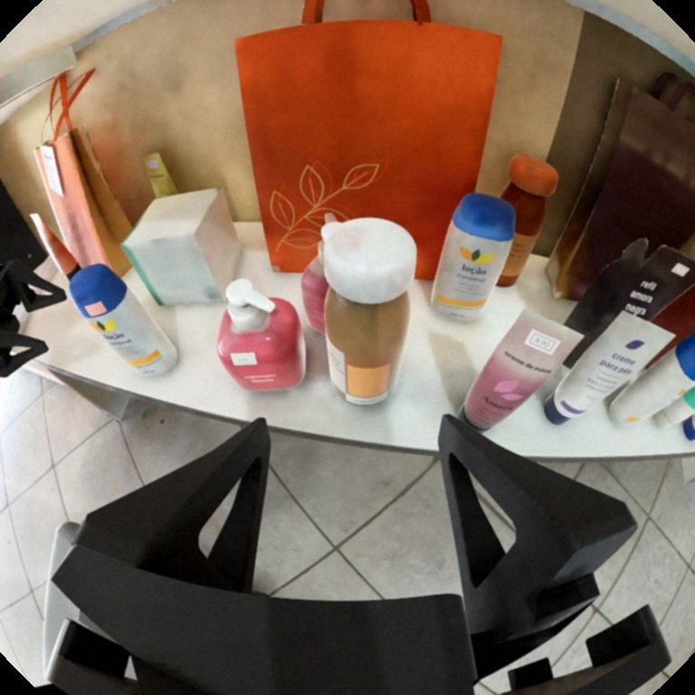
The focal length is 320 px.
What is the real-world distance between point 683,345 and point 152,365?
1.621 feet

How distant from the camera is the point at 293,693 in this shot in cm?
2.2

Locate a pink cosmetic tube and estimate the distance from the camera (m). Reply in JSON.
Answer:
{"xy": [534, 355], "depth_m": 0.165}

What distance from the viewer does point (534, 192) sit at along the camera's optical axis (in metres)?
0.242

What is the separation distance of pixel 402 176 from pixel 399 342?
0.170 meters

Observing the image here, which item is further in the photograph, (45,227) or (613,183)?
(45,227)

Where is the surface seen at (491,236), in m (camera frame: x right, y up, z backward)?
(0.116, 0.089, -0.228)

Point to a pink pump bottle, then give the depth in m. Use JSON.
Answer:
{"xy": [253, 352], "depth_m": 0.233}

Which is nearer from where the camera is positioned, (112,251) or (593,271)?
(593,271)

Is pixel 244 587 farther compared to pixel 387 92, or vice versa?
pixel 387 92

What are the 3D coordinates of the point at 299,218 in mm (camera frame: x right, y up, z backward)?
(-51, 135, -312)

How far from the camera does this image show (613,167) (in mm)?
208

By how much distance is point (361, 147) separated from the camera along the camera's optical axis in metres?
0.248

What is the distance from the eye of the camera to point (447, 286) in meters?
0.290

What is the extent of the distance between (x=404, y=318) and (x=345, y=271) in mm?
56

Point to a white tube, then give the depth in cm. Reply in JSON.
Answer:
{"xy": [584, 382], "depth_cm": 20.5}

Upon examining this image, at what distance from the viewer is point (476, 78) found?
17.9 cm

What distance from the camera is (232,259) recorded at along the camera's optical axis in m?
0.361

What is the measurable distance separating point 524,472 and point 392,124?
277mm

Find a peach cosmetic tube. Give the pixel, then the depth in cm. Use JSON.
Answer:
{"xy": [57, 252], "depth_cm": 34.0}

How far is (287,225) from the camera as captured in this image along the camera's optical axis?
1.050 ft

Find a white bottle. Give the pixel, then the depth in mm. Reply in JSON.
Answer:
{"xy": [130, 337], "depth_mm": 240}

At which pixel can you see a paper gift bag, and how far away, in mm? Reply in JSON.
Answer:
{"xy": [87, 215], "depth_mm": 303}
